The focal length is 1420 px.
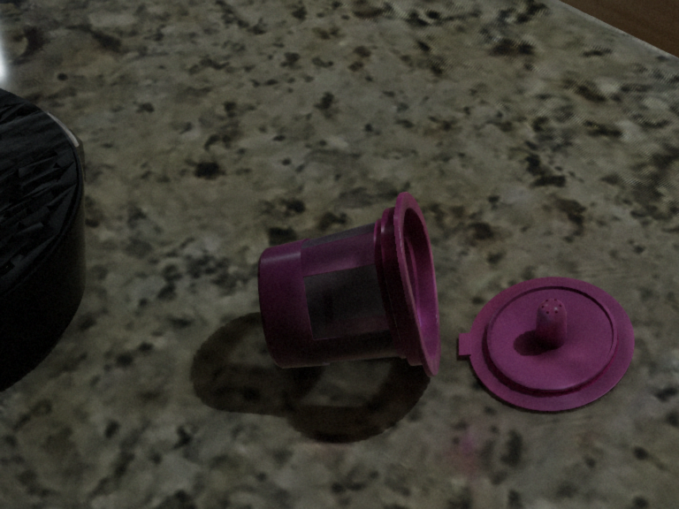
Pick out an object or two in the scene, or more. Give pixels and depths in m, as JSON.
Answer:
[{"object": "pink container", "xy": [378, 306], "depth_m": 0.382}]

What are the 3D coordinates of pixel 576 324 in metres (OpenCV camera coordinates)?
(0.070, 0.021, 0.419)

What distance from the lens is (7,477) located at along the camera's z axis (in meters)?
0.388

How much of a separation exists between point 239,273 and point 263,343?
0.030 m

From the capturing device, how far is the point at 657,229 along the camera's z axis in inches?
17.74

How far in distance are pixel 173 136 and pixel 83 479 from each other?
0.145 metres

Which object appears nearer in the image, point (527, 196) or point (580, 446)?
point (580, 446)

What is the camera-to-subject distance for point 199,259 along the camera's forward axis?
446 mm

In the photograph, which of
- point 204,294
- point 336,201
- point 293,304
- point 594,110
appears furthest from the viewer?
point 594,110

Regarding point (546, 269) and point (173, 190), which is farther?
point (173, 190)

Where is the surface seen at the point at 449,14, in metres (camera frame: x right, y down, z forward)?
(0.042, -0.091, 0.536)

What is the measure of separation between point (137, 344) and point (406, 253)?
8.4cm

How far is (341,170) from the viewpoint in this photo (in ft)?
1.557

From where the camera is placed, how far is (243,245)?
0.450 m

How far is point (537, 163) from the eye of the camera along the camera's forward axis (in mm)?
474

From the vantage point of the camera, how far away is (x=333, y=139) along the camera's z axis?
48.6 centimetres

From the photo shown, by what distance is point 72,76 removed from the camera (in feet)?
1.688

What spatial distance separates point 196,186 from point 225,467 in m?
0.116
